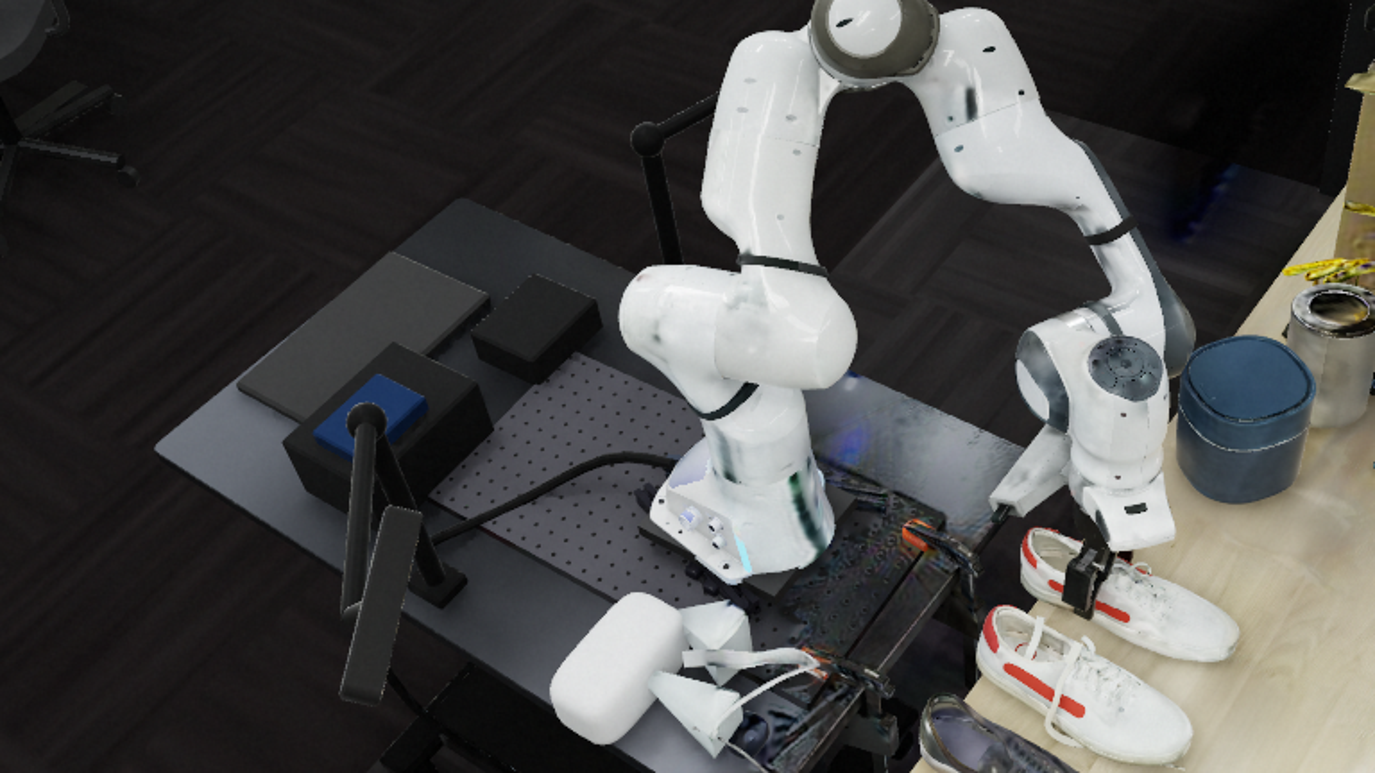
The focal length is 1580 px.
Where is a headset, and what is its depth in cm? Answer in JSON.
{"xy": [634, 628], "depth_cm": 174.3}
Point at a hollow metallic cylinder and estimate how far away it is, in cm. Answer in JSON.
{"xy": [1345, 310], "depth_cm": 178.6}
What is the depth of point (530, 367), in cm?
212.5
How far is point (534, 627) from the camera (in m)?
1.874
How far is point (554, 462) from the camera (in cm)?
204.2
